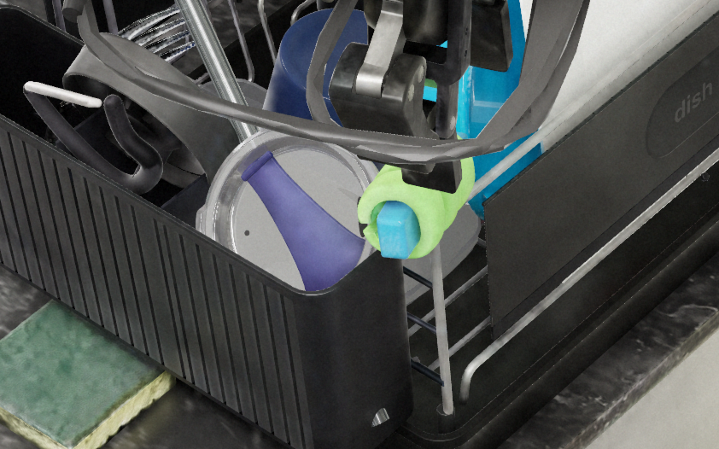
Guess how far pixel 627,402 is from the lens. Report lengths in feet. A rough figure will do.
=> 4
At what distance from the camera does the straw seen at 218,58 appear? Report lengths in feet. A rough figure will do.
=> 4
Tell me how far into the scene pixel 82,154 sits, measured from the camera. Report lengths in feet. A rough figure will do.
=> 4
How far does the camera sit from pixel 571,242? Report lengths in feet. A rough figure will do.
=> 4
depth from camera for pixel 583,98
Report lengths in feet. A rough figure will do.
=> 4
